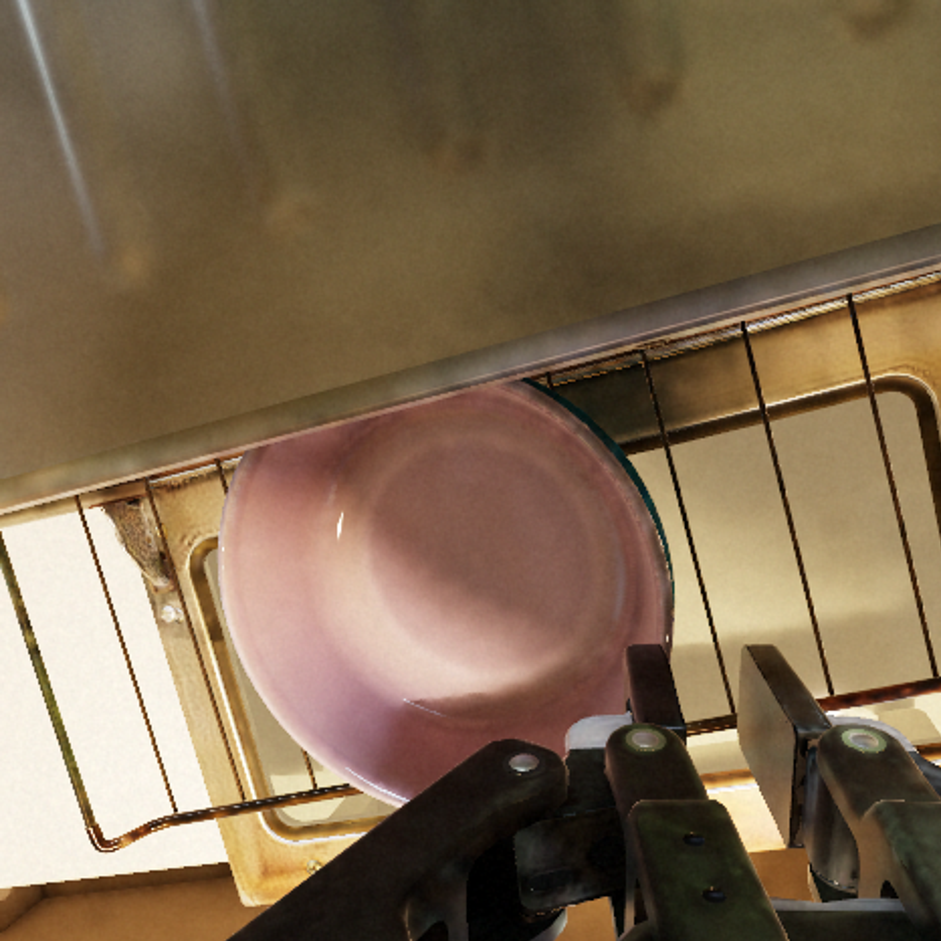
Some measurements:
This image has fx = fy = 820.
TCP aim correction toward point (356, 703): 3.3in to the left, 1.2in down
TCP aim correction toward point (707, 358): 1.1in to the right, 2.4in up
estimated depth of the oven wire rack at pixel (33, 655): 10.2in
the oven wire rack at pixel (33, 655) left-right offset from the fingertips: 7.6in to the left
tool tip to point (354, 600) along axis: 2.8in
sideways offset of point (354, 600) from fingertips: 3.4in to the left
